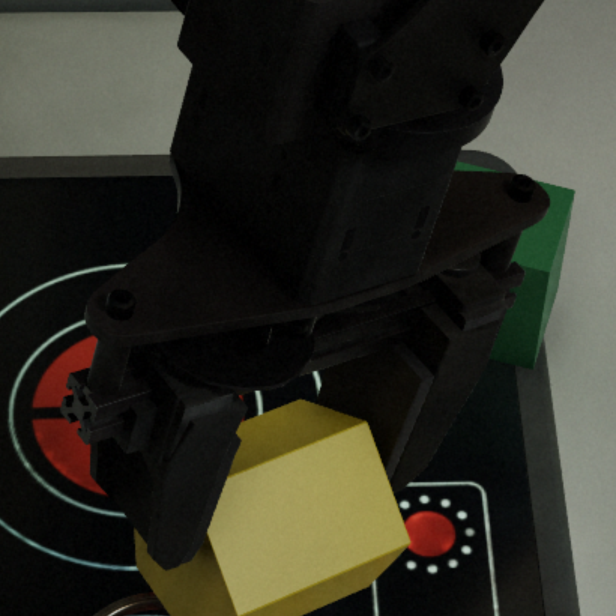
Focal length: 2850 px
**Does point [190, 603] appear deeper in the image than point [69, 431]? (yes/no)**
no

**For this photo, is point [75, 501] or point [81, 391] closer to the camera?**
point [81, 391]

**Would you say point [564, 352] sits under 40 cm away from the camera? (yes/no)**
no

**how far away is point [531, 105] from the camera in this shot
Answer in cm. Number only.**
76.0

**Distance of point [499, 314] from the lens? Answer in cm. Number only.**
53.6

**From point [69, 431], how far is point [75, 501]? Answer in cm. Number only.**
2.0

